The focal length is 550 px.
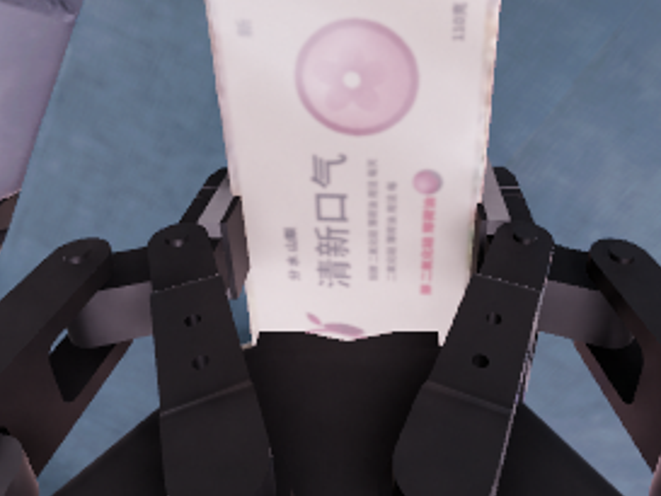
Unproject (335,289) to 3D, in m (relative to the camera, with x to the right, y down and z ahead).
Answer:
(0.003, 0.008, 0.149)

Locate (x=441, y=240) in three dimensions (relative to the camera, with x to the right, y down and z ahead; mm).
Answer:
(28, -4, 135)

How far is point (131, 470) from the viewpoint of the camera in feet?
0.276

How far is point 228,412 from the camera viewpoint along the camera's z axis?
0.079 meters

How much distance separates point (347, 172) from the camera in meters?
0.127

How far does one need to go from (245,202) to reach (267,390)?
2.20 inches

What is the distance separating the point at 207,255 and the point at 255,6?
51mm

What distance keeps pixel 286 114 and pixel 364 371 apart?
5.7 centimetres

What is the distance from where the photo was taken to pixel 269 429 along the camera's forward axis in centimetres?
8.7

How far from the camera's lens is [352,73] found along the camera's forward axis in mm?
111

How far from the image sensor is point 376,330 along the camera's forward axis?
15.7 centimetres

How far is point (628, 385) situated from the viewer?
10.9cm

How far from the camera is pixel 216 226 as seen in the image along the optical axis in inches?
5.01

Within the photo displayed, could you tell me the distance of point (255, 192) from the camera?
134 mm

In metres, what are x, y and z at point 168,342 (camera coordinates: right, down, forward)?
(-0.024, 0.012, 0.092)

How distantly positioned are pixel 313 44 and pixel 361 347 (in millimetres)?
59
